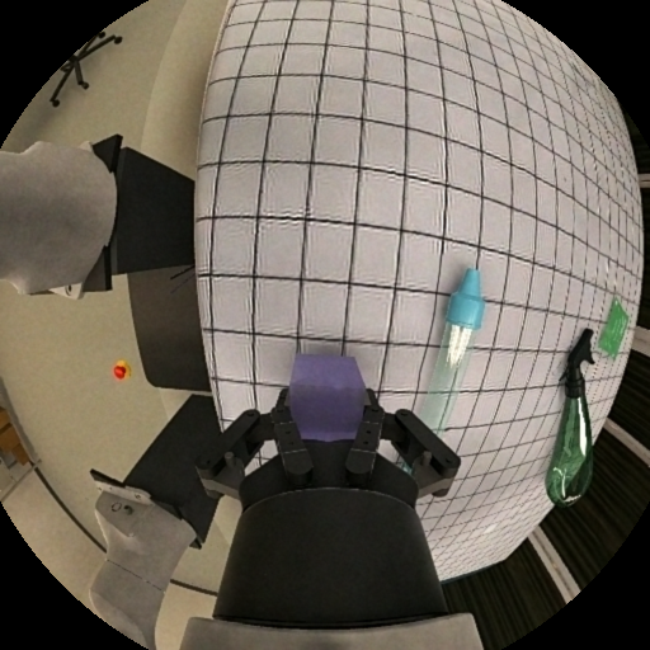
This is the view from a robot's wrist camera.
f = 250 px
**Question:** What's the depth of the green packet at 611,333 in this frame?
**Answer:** Roughly 0.215 meters

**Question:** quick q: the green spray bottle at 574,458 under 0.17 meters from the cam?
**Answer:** No

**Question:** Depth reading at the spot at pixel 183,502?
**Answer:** Roughly 0.303 meters

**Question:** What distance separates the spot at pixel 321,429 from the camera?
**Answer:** Roughly 0.165 meters

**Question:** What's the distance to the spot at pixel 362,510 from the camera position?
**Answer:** Roughly 0.060 meters

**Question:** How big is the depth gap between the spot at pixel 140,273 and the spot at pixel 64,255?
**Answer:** Roughly 0.593 meters

